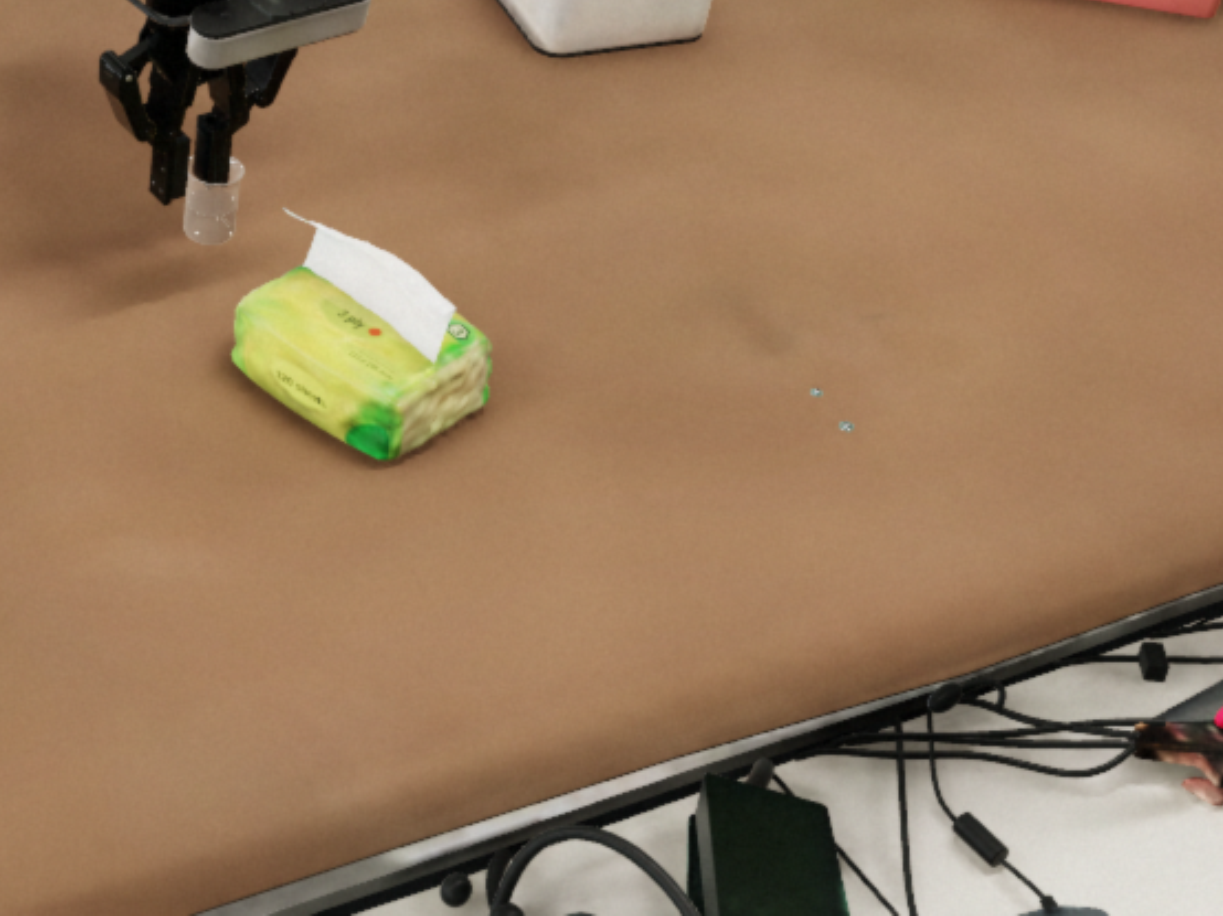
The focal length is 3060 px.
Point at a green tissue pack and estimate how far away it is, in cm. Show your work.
Pixel: (316, 332)
Opposite edges: (234, 330), (482, 405)
Apparent size = sqrt((482 - 234)**2 + (405 - 330)**2) = 259 px
Real size ~ 15.8 cm
Depth = focal length * real size / apparent size = 3060 * 15.8 / 259 = 186.7 cm
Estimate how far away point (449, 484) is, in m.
1.828
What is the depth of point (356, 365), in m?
1.815
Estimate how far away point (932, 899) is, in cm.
163.0
